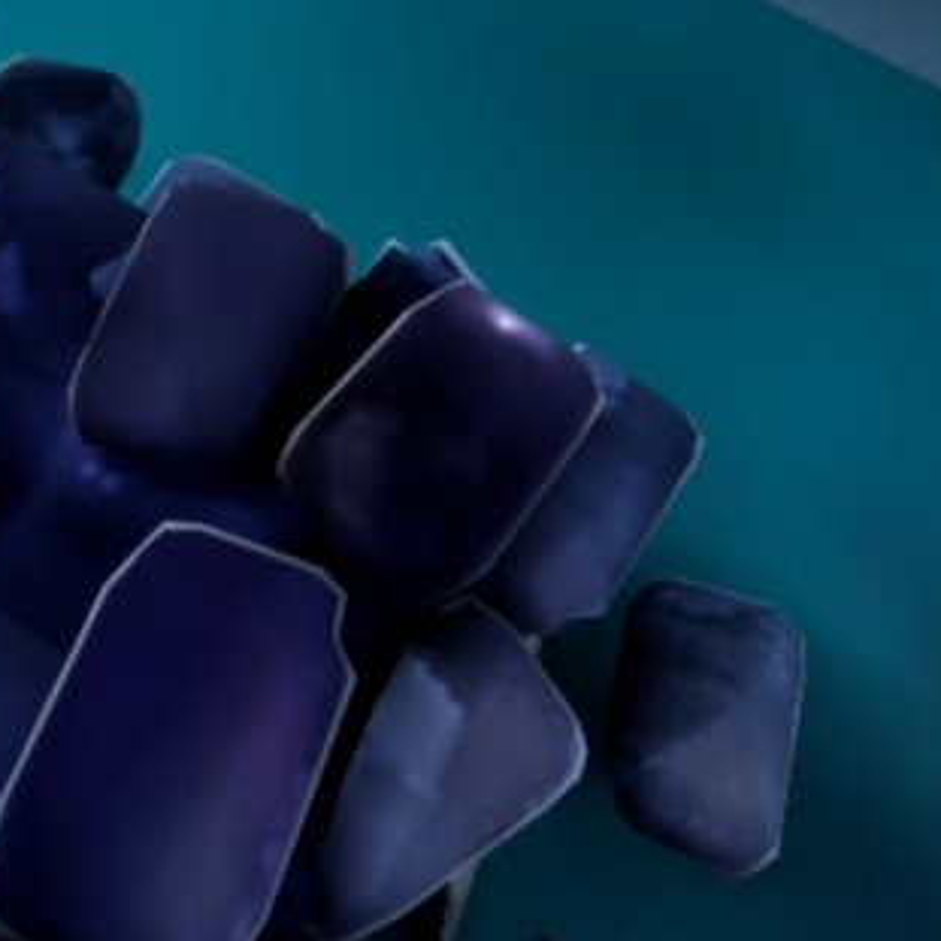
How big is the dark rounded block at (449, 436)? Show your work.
Physical size ≈ 6.9 cm
Edge pixels: (339, 555), (546, 333)
Size in pixels = √((546 - 339)² + (555 - 333)²) = 304 px
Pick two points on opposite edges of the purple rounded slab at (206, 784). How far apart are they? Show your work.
Physical size ≈ 5.2 cm
Edge pixels: (45, 708), (299, 829)
Size in pixels = √((299 - 45)² + (829 - 708)²) = 281 px
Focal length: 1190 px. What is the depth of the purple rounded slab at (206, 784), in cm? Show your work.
Depth = focal length · physical size / size in pixels = 1190 · 5.2 / 281 = 22.0 cm
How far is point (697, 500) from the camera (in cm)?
42.2
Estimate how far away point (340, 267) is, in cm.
28.5
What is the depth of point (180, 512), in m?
0.265
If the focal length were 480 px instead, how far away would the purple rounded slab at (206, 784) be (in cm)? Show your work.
Depth = focal length · physical size / size in pixels = 480 · 5.2 / 281 = 8.9 cm
